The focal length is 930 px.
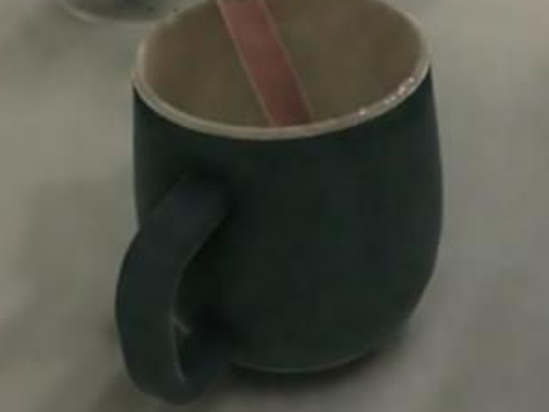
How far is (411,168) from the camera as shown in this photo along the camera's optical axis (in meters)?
0.239

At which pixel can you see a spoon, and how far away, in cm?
[279, 105], 25.6 cm

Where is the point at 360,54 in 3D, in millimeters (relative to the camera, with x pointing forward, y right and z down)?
(284, 26, -46)

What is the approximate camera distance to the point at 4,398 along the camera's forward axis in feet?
0.903

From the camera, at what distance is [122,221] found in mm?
338

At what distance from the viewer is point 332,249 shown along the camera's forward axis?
236mm

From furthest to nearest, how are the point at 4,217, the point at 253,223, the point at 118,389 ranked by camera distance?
the point at 4,217 > the point at 118,389 > the point at 253,223

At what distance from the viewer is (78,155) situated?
1.220ft

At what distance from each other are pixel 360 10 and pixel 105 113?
157 millimetres

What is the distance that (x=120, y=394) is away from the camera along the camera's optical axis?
0.900 feet

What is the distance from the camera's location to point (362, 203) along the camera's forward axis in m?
0.232

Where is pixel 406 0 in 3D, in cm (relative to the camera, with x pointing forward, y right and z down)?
(45.6, 6.3, -9.8)

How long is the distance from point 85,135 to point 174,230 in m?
0.180

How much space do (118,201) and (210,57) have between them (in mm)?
85

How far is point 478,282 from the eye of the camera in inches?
11.95

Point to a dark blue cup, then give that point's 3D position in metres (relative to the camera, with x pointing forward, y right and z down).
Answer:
(367, 171), at (0.229, 0.023, -0.008)

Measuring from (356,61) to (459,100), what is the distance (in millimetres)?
112

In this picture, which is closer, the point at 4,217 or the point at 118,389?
the point at 118,389

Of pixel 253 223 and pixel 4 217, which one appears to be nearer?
pixel 253 223
